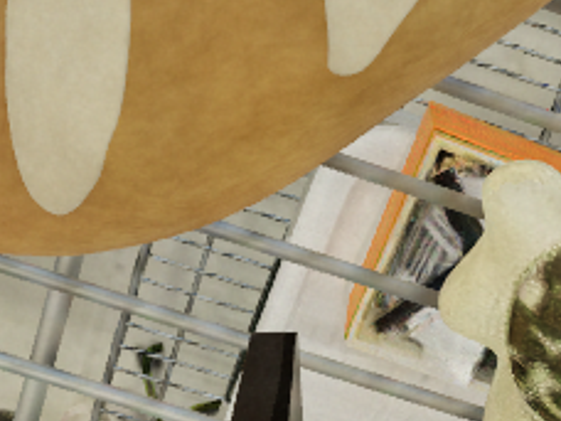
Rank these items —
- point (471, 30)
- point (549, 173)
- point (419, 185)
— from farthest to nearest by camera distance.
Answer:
1. point (419, 185)
2. point (549, 173)
3. point (471, 30)

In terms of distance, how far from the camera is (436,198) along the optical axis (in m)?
0.198

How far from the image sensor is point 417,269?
1.970 feet

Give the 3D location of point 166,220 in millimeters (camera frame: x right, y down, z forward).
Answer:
(-17, 2, 163)

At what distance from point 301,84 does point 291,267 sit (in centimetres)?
49.7

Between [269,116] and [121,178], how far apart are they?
0.023 m

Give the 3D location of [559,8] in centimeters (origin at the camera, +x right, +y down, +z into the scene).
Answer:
(4.9, -3.6, 18.6)

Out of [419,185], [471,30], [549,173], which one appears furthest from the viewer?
[419,185]

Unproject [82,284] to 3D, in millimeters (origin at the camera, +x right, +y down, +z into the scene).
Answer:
(-38, 14, 210)

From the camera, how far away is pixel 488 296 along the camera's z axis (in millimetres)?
177

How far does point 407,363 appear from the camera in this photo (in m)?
0.597

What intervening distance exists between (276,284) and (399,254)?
7.7cm

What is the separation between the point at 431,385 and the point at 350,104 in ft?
1.753

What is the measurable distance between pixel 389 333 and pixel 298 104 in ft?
1.520

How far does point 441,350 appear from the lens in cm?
60.4

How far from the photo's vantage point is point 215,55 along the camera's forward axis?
0.142m

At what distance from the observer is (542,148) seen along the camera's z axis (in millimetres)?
607

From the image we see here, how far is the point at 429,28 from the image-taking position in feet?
0.480

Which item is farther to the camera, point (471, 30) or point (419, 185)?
point (419, 185)

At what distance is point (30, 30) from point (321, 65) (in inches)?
1.51

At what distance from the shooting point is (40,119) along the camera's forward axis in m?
0.150
